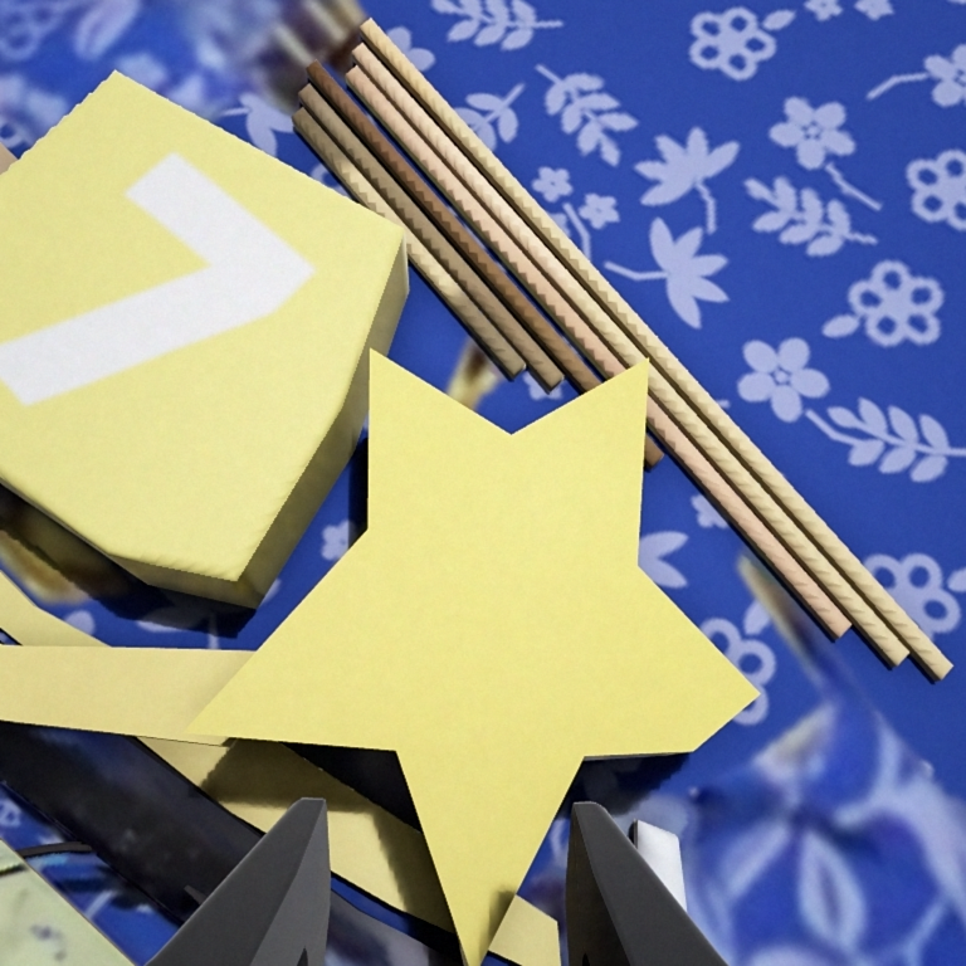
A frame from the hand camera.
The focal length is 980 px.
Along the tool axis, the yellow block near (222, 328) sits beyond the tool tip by 0.081 m.
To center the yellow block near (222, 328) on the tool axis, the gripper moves 0.040 m left and 0.036 m up.
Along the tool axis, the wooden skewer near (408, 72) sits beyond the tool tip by 0.143 m.
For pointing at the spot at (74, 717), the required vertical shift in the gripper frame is down.
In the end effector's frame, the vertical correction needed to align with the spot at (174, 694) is 0.018 m down.
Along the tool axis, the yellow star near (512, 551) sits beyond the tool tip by 0.049 m.
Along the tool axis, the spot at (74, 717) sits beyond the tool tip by 0.049 m.
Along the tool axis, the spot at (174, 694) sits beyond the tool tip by 0.052 m.
